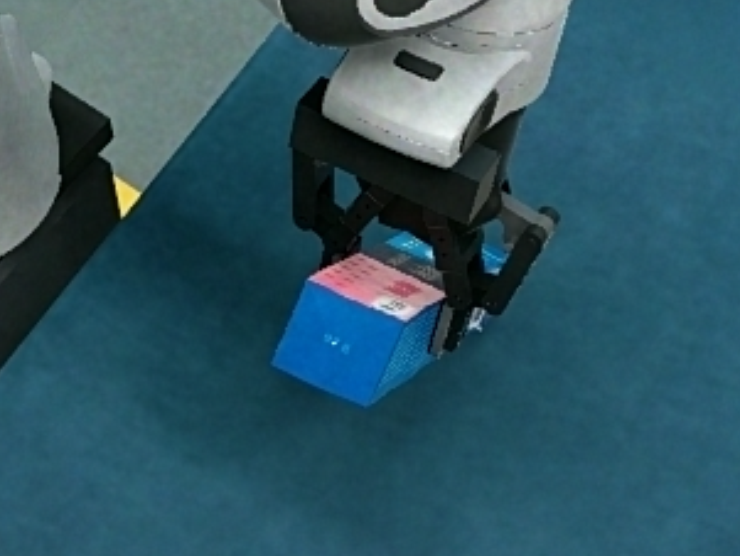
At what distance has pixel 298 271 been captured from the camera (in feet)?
4.076

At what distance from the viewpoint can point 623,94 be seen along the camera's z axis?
1301 mm

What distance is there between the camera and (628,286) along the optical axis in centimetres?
123.8

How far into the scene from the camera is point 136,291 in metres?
1.236

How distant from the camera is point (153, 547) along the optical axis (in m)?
1.161

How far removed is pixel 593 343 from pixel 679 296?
60 mm

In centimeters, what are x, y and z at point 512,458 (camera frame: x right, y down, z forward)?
(8.0, 10.2, 118.7)

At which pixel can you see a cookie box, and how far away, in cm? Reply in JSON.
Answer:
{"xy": [382, 343], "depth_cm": 99.5}

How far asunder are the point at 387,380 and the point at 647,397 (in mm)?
241

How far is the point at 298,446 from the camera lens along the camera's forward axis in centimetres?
119.0

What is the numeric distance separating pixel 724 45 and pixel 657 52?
0.042m

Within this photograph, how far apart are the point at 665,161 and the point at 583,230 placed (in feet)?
0.232

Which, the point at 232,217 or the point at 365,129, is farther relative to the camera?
the point at 232,217

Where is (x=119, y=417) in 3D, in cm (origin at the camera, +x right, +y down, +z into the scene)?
(-14.4, 7.9, 119.8)

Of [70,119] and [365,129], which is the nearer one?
[365,129]

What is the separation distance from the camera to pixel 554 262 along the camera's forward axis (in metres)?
1.246

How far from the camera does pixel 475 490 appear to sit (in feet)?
3.864
